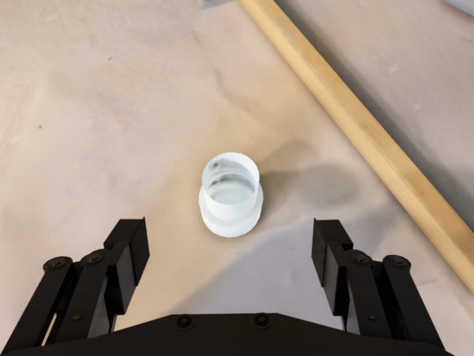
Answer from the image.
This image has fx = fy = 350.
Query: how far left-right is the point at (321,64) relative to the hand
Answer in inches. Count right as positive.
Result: 2.4
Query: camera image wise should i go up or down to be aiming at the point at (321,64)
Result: up
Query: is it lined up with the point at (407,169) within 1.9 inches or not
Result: No
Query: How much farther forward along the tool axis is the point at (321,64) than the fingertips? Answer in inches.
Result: 5.7
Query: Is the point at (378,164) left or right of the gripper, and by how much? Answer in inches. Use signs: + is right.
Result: 3.7
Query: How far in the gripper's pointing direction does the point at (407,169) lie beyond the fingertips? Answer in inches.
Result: 3.3
